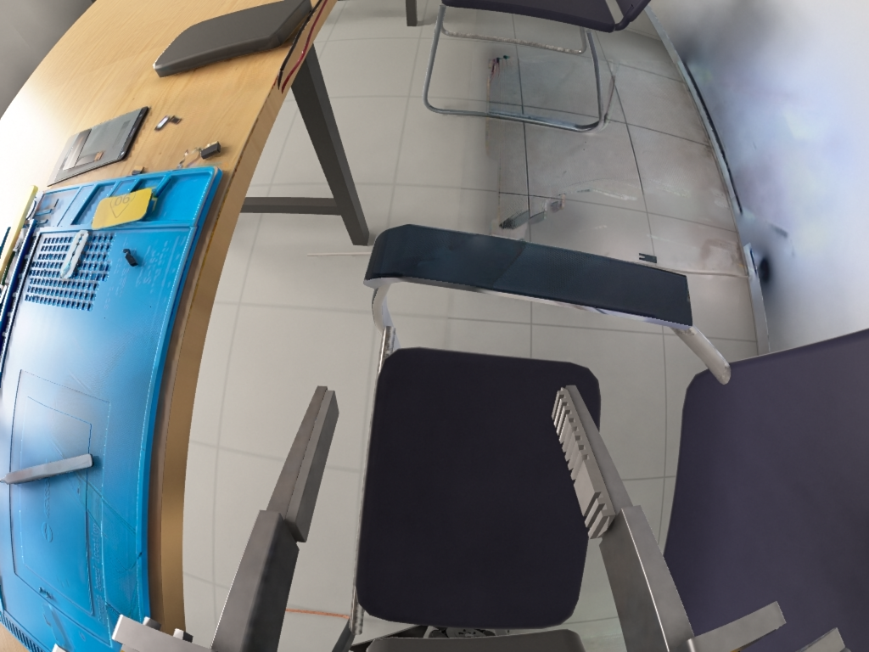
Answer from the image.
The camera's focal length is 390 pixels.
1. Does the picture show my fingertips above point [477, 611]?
yep
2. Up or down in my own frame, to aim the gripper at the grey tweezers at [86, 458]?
down
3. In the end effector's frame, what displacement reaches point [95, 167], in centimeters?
32.1 left, 9.5 up, 18.5 forward
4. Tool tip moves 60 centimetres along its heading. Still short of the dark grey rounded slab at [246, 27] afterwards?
nope
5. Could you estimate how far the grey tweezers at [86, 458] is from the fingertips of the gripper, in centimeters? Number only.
25.0
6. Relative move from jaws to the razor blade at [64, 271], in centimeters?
30.5 left, 2.1 up, 10.6 forward
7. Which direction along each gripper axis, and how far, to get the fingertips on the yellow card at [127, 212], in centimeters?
23.6 left, 5.3 up, 13.4 forward
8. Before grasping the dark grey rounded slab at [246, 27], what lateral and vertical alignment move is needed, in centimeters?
18.7 left, 20.6 up
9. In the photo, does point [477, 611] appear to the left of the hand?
nope
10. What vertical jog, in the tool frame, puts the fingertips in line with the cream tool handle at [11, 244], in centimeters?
5.2 up
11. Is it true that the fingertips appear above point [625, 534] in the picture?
yep
